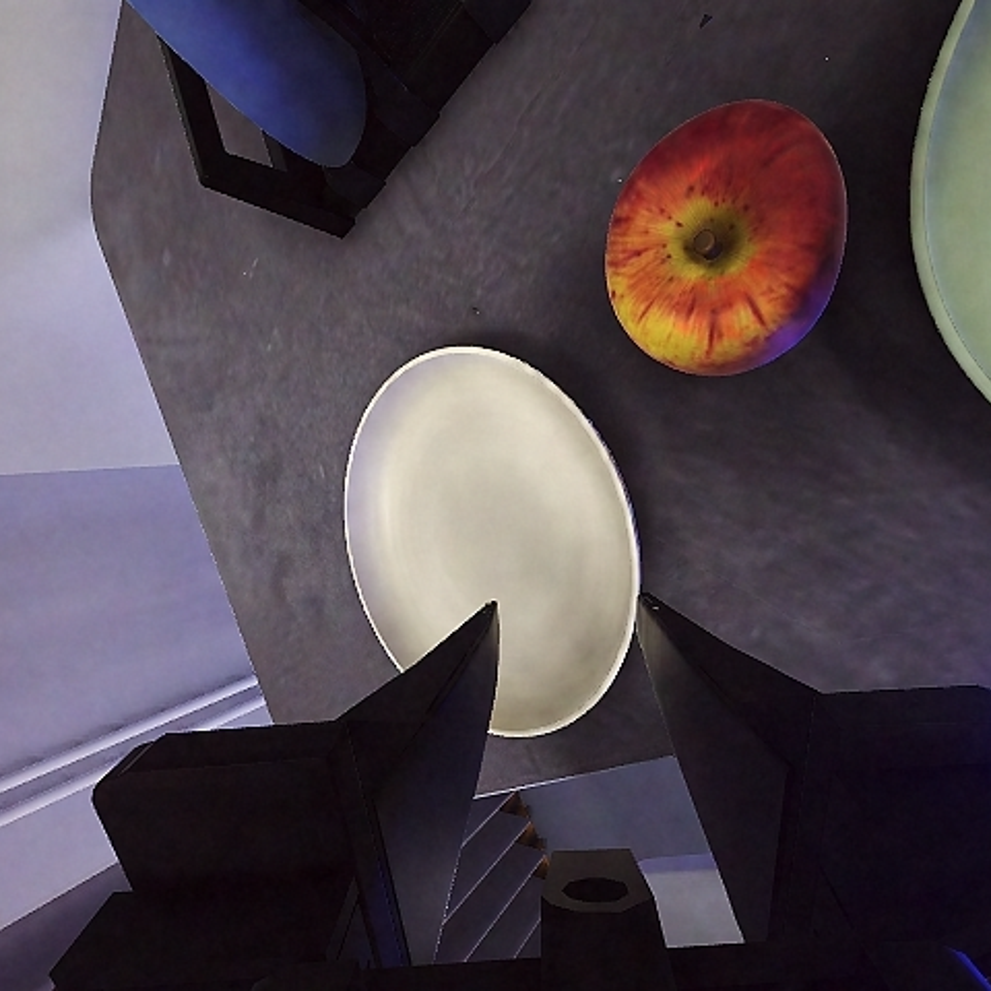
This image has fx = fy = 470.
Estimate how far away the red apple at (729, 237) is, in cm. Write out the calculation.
True size ≈ 6.1 cm
Endpoints: (606, 237), (845, 237)
Size in the image = 845 - 606 = 239 px
Distance from the camera = focal length * true size / size in the image = 470 * 6.1 / 239 = 12.0 cm
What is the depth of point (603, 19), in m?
0.191
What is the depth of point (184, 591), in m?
1.014
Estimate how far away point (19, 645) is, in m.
0.810
